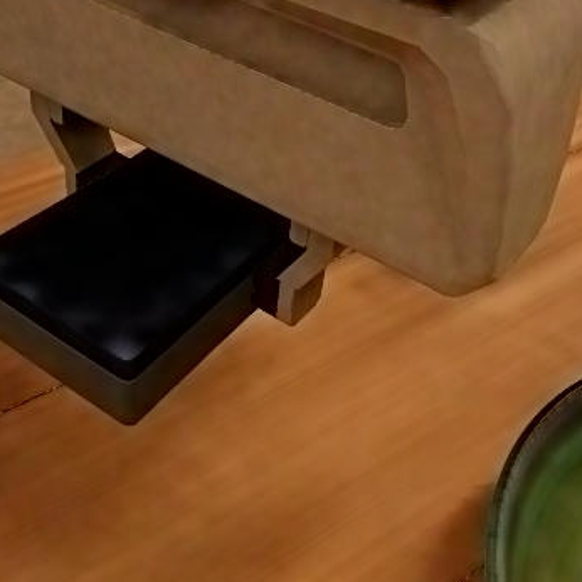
camera distance: the surface at (x=189, y=243) less than the surface at (x=317, y=5)? (Y/N)
N
camera distance: the surface at (x=525, y=258) less than the surface at (x=88, y=268)? (Y/N)
N
camera distance: the surface at (x=559, y=170) less than the surface at (x=219, y=305)? (Y/N)
Y
camera distance: the surface at (x=313, y=172) less than the dark rectangular block near (x=174, y=264)? (Y/N)
Y
Length of the straight line joining the surface at (x=88, y=268) and the dark rectangular block near (x=174, y=264)? Measure in cm.
roughly 2.4 centimetres
How far is the surface at (x=189, y=243) to the surface at (x=317, y=5)? Measure in cm.
I get 9.9 centimetres.
